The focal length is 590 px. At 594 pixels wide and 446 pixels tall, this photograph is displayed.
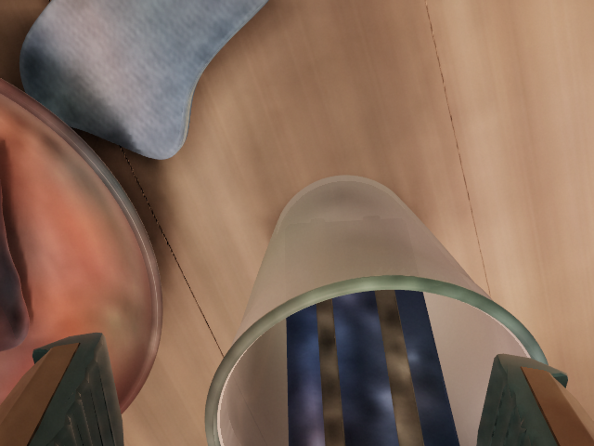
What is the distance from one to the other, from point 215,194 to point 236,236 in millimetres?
24

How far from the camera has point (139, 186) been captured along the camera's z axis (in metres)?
0.28

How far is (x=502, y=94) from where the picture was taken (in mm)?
261

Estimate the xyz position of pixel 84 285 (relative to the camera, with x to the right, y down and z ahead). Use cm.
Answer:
(-10.3, 3.1, 28.7)

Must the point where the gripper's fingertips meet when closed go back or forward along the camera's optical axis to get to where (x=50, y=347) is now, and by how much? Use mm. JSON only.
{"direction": "back", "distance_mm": 19}

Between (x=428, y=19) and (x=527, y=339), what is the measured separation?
0.476ft

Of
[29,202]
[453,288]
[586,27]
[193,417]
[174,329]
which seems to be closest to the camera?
[453,288]

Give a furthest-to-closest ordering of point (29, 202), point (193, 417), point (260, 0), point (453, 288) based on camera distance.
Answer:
1. point (193, 417)
2. point (29, 202)
3. point (260, 0)
4. point (453, 288)

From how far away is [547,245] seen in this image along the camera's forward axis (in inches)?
11.61

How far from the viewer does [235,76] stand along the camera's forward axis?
256mm

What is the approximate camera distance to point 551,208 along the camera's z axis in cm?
28.6

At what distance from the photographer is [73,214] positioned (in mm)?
270

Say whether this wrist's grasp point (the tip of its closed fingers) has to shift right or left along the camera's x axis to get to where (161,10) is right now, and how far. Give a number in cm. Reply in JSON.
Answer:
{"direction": "left", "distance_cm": 5.2}

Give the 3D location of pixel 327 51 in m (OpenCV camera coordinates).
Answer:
(0.013, -0.073, 0.252)

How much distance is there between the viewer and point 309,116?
26.4 centimetres

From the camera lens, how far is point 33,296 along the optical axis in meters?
0.29

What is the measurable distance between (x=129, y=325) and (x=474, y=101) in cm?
18.8

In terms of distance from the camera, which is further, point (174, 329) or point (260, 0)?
point (174, 329)

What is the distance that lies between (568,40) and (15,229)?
26.2 cm

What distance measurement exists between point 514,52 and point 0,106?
214 mm

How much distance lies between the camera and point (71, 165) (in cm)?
25.0

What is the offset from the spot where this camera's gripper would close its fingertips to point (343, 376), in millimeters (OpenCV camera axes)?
(17, 21, 80)

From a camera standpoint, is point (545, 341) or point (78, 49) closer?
point (78, 49)

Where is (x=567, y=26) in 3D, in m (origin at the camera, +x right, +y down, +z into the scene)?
(0.114, -0.083, 0.249)

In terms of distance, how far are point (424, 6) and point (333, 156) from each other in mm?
75

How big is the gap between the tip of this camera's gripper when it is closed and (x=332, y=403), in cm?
7.8

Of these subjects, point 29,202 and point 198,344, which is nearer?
point 29,202
